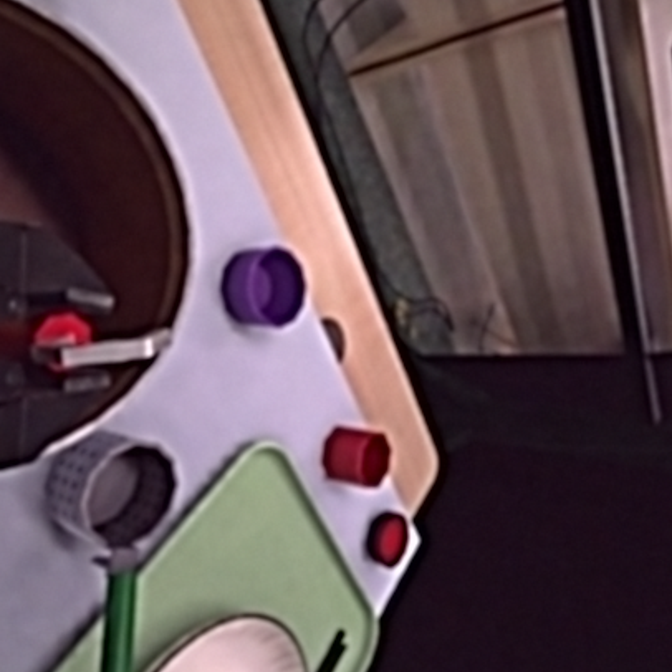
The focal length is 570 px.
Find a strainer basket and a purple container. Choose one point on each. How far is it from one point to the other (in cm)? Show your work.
Strainer basket: pixel (85, 489), depth ≈ 28.4 cm
Purple container: pixel (277, 298), depth ≈ 43.2 cm
Difference across the image ≈ 12.7 cm
Depth difference = 43.2 - 28.4 = 14.8 cm
Straight-line distance = √(difference across the image² + depth difference²) = √(12.7² + 14.8²) = 19.5 cm
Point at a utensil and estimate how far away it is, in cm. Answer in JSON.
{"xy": [35, 340], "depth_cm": 14.0}
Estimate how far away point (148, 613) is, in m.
0.35
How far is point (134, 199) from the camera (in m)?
0.27
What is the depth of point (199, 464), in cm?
38.9
